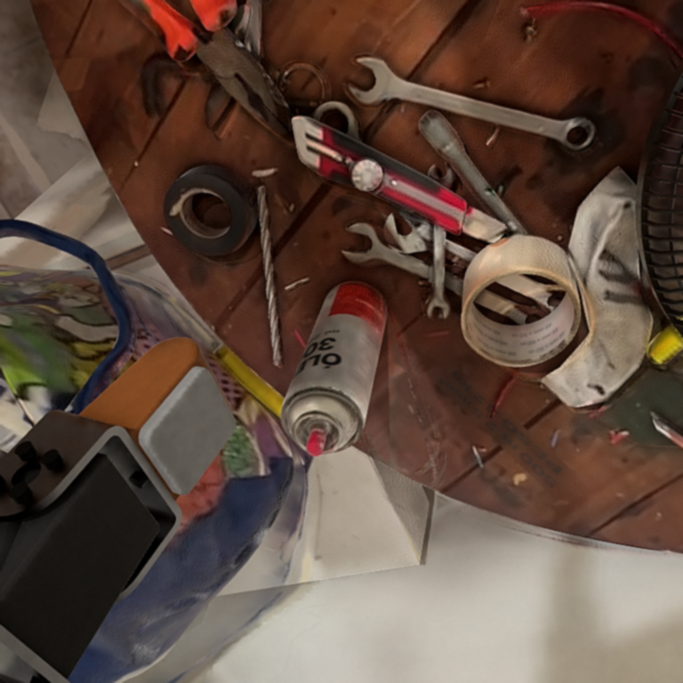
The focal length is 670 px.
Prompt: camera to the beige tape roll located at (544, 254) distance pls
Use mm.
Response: about 466 millimeters

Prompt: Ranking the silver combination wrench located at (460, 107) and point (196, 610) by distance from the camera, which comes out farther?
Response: point (196, 610)

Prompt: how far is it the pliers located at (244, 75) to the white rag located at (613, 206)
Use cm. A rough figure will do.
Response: about 27 centimeters

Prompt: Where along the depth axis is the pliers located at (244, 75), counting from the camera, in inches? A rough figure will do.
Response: about 18 inches

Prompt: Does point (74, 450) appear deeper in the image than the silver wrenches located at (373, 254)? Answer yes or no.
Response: no

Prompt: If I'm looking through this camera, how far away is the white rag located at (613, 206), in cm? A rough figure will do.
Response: about 46 centimeters

